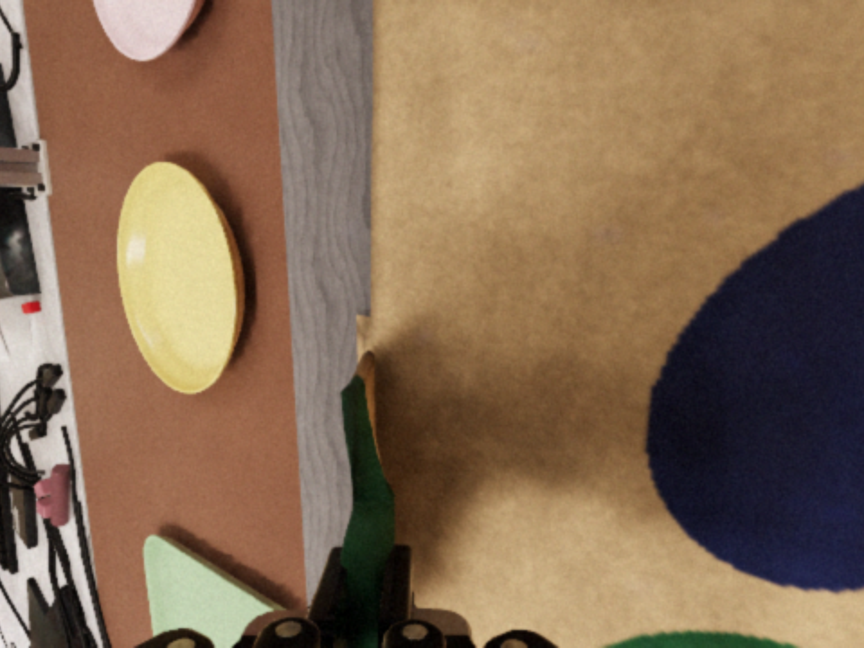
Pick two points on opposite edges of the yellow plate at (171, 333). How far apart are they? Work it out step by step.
Real span ≈ 18.7 cm
Edges: (158, 162), (203, 390)
Span in the image = √((203 - 158)² + (390 - 162)²) = 232 px
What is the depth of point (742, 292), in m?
0.13
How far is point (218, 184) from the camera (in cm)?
44.7
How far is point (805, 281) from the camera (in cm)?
11.9
